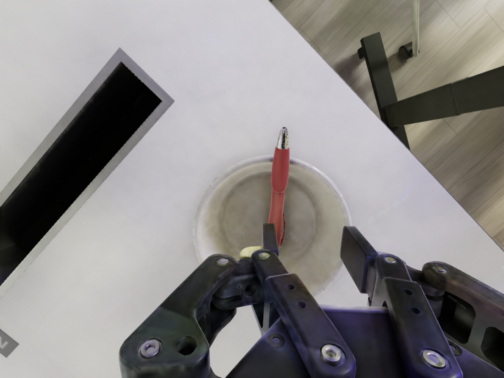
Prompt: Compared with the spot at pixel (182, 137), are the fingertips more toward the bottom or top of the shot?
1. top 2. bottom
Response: 2. bottom

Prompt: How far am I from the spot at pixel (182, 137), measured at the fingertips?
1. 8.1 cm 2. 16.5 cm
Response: 2. 16.5 cm

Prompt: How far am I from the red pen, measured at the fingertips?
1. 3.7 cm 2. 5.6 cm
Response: 2. 5.6 cm

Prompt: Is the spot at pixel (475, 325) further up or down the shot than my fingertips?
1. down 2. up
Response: 1. down

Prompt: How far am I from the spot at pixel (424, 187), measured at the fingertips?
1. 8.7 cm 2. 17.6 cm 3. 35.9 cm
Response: 2. 17.6 cm

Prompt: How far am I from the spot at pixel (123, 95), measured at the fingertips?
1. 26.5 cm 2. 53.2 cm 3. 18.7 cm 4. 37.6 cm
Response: 1. 26.5 cm

